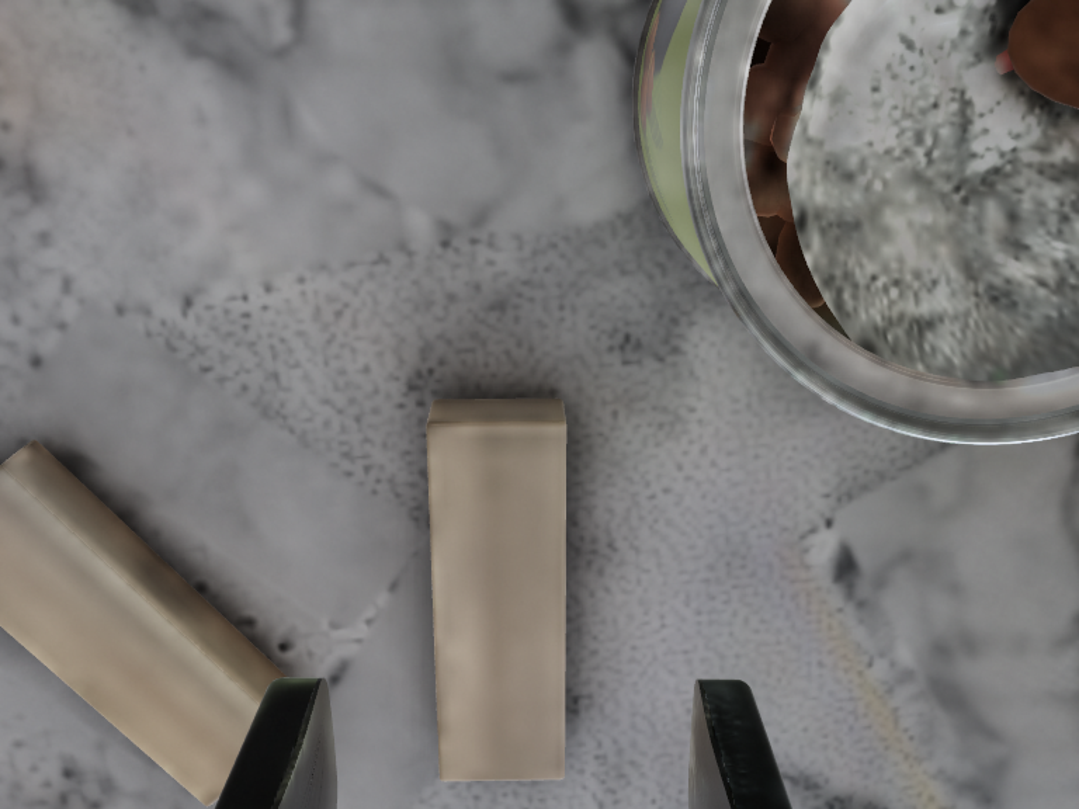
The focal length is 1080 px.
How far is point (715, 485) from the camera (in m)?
0.213
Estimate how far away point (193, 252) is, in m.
0.197
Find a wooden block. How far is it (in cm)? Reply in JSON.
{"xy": [521, 464], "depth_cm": 19.4}
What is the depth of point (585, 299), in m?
0.201
